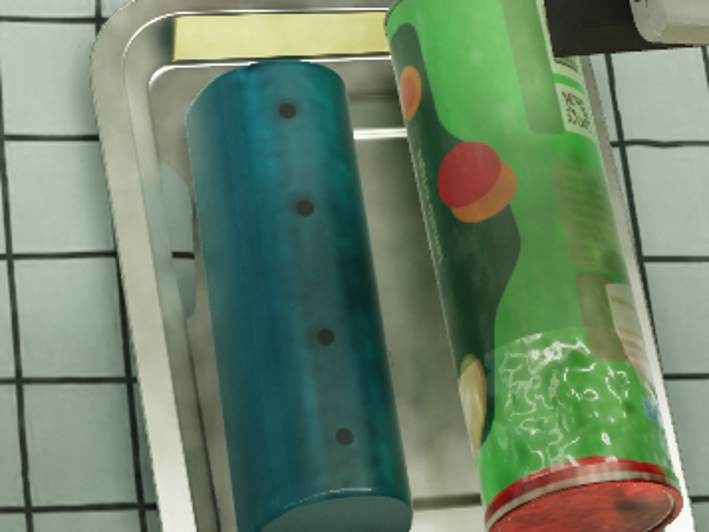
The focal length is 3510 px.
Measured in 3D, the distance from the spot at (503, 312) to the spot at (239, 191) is 10.2 cm.
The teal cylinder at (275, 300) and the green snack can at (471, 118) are 9.5 cm apart.
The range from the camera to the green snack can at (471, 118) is 119.8 cm.
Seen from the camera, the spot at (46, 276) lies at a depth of 120.2 cm.
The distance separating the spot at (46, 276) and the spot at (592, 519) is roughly 20.5 cm.
